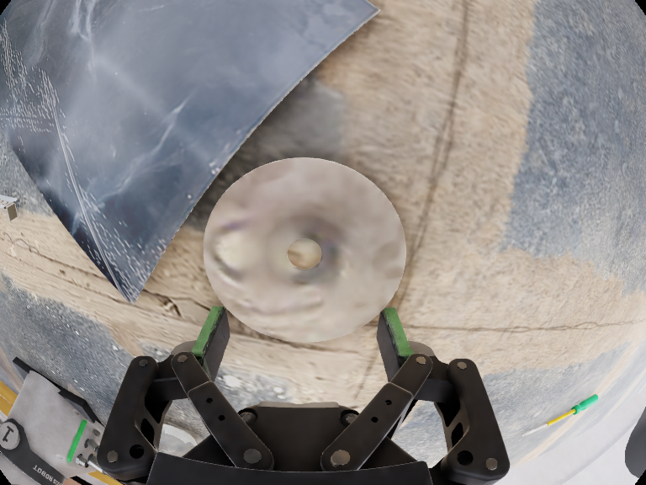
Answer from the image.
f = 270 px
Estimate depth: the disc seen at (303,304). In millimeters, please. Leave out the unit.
144
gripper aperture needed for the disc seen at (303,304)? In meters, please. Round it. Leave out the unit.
0.10
